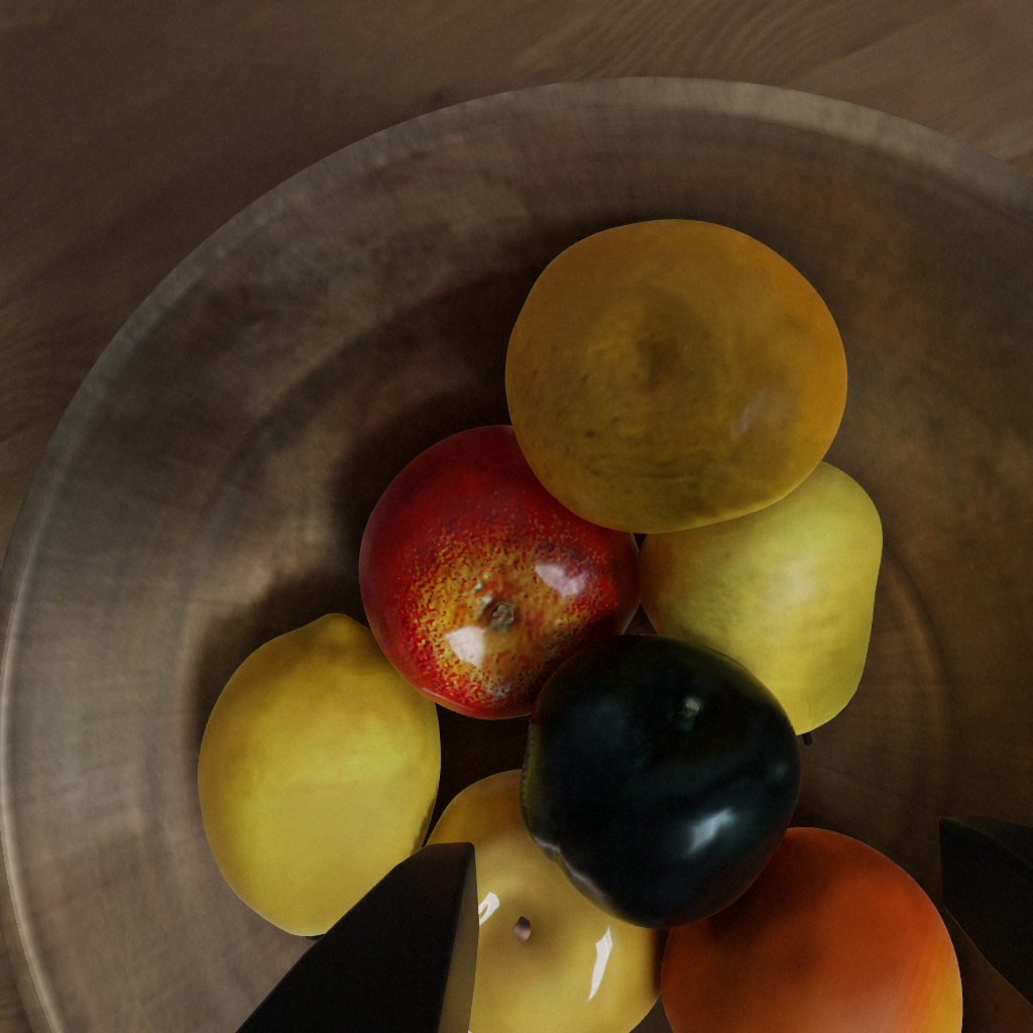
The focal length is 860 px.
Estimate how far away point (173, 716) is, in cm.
26.0
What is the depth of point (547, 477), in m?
0.198
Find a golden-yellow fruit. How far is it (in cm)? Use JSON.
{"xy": [634, 345], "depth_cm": 17.9}
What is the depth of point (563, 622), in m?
0.214
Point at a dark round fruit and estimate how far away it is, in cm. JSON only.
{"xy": [691, 756], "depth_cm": 18.2}
